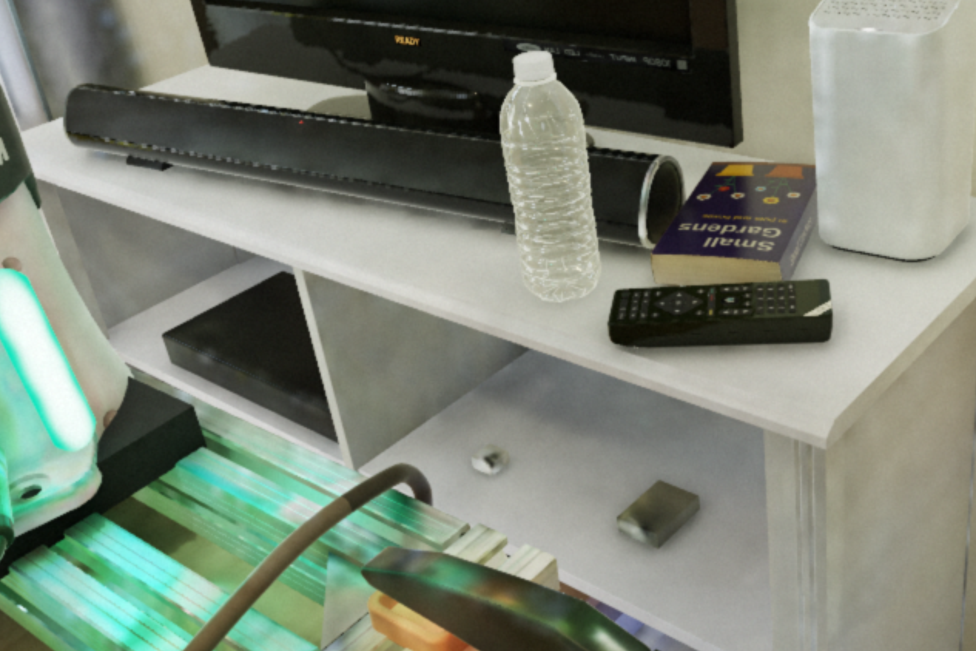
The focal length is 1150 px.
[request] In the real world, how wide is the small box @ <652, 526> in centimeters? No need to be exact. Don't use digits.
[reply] Seven centimetres.
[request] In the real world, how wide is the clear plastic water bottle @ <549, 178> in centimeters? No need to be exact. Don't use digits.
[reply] Six centimetres.
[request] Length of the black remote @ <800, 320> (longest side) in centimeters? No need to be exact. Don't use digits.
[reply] Sixteen centimetres.
